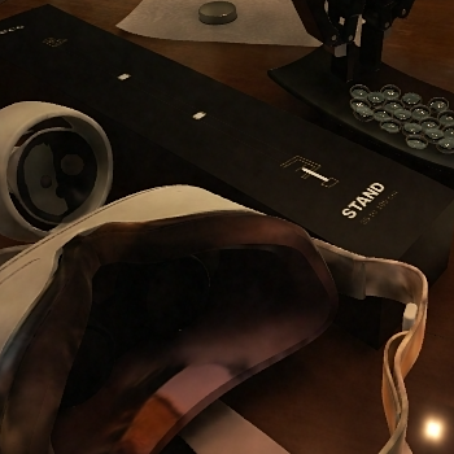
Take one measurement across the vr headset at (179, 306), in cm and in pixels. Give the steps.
True size ≈ 12.7 cm
Endpoints: (179, 185), (179, 434)
Size in pixels = 434 - 185 = 249 px
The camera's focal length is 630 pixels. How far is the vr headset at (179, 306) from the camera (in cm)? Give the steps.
Depth = focal length · true size / size in pixels = 630 · 12.7 / 249 = 32.1 cm
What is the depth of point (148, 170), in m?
0.44
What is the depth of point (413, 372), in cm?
35.7
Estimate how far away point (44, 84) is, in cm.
48.1
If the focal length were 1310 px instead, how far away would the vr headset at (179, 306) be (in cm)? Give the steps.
Depth = focal length · true size / size in pixels = 1310 · 12.7 / 249 = 66.8 cm
